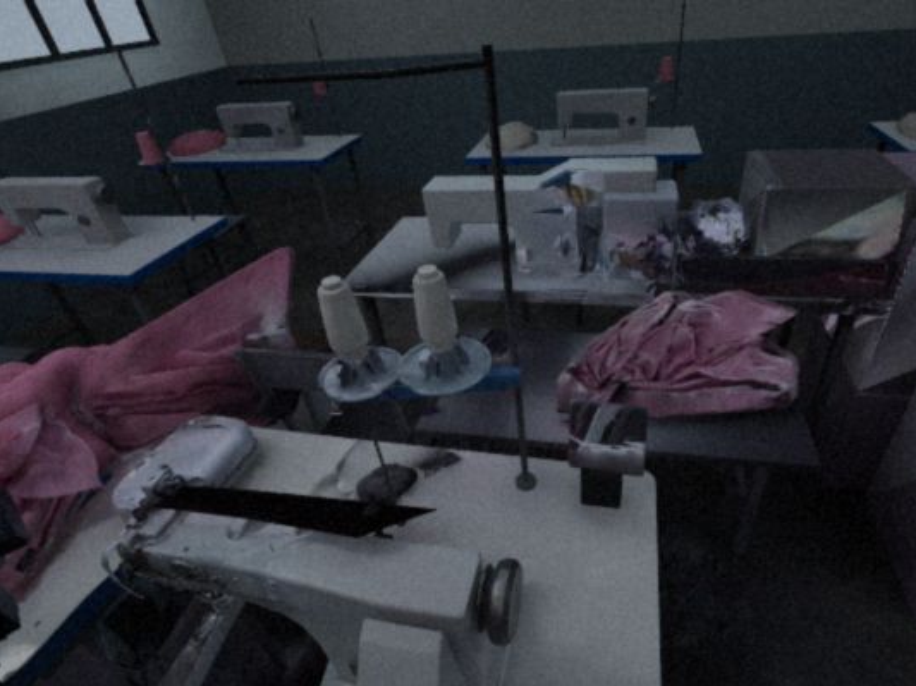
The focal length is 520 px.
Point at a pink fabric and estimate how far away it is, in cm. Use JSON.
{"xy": [696, 346], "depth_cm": 126.3}
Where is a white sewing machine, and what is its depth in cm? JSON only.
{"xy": [377, 614], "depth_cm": 55.3}
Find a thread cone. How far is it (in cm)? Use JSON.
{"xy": [341, 306], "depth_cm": 71.8}
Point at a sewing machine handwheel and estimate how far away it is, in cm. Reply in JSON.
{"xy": [492, 614], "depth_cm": 53.1}
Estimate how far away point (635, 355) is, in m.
1.28
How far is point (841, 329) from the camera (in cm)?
149.4
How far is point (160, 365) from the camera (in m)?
1.14
